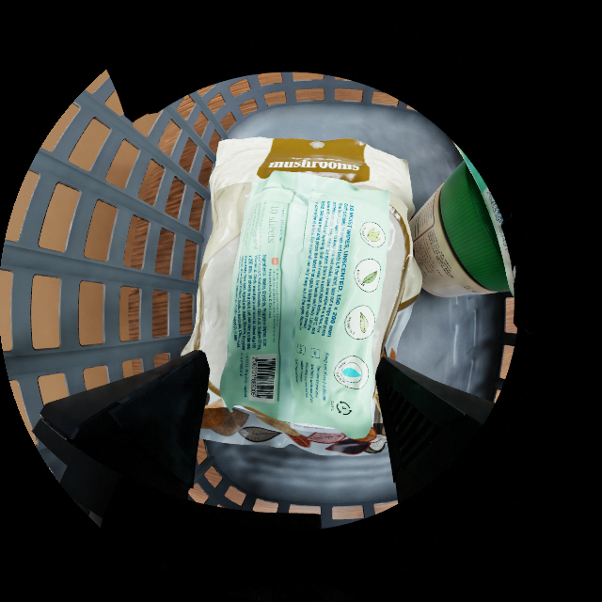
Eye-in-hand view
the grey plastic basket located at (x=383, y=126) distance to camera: 14.1 centimetres
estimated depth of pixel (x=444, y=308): 13.0 centimetres
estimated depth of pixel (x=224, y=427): 10.7 centimetres
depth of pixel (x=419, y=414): 6.1 centimetres
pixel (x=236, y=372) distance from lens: 9.4 centimetres
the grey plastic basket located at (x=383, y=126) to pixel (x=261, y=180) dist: 15.0 centimetres
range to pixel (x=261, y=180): 10.0 centimetres
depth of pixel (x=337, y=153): 11.8 centimetres
